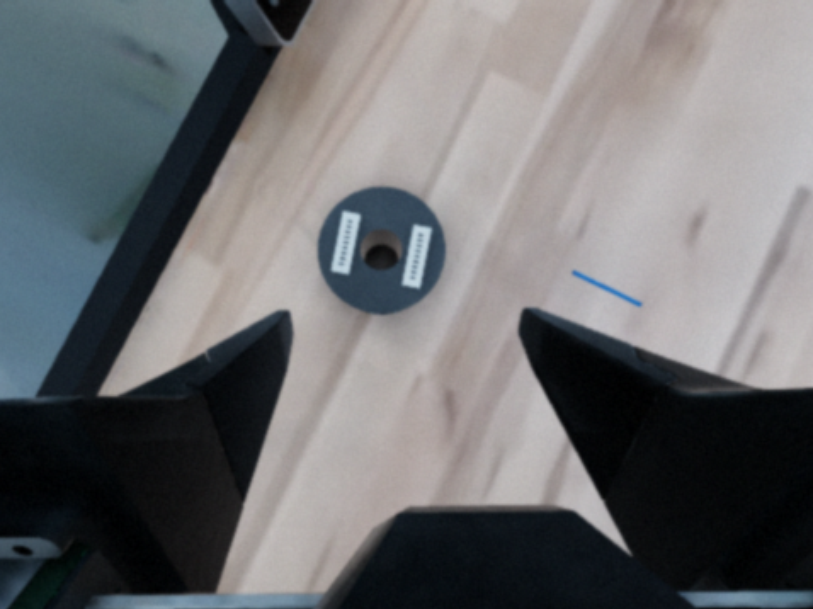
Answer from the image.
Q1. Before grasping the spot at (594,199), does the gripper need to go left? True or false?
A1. False

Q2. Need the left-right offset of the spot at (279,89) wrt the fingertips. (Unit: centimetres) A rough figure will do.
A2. My estimate is 8 cm left.

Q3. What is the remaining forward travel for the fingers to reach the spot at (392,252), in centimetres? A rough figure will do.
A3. Roughly 11 cm.

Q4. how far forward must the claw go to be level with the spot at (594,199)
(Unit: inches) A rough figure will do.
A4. Looks like 5 in.

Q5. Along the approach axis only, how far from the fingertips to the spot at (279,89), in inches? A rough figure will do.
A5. 6 in in the pointing direction.

